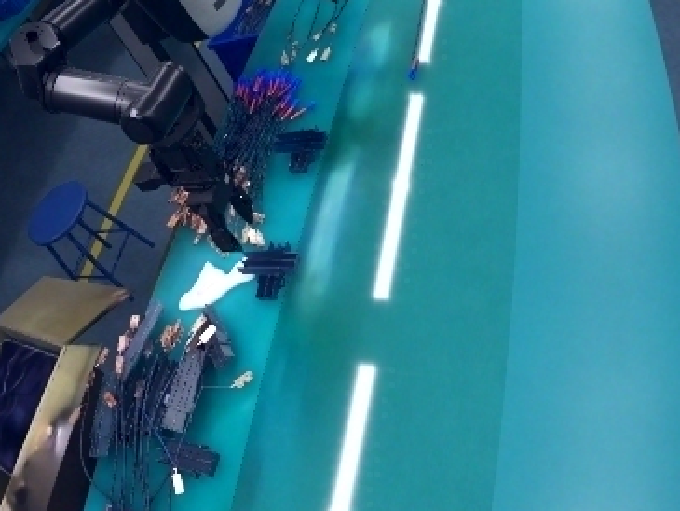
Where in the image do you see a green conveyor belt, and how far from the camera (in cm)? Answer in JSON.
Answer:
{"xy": [407, 243], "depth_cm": 121.7}

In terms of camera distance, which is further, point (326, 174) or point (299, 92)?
point (299, 92)

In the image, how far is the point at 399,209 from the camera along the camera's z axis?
50.00 inches

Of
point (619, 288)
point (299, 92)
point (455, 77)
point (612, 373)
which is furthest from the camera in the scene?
point (299, 92)

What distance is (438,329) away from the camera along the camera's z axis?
1092 mm

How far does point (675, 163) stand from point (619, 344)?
41.7cm

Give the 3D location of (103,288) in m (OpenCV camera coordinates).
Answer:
(-0.619, 0.083, 1.537)

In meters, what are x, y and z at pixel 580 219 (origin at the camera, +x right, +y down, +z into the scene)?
(0.455, -0.070, 1.111)

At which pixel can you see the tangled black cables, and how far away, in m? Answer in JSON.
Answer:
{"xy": [285, 99], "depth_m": 1.564}

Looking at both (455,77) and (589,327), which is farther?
(455,77)

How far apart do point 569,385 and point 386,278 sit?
0.407m

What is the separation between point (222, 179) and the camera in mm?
1060

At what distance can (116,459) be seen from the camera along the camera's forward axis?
1.117 m

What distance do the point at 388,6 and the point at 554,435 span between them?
129.3 cm

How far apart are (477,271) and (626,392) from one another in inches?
14.09

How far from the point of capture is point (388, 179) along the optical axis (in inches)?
52.17

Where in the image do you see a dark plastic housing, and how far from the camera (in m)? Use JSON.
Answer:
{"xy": [183, 385], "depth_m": 1.158}

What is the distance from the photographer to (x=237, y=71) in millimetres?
2311

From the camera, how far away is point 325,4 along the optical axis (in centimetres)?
181.1

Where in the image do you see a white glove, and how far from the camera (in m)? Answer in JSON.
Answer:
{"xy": [215, 286], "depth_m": 1.309}

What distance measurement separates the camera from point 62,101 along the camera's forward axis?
89.7 centimetres
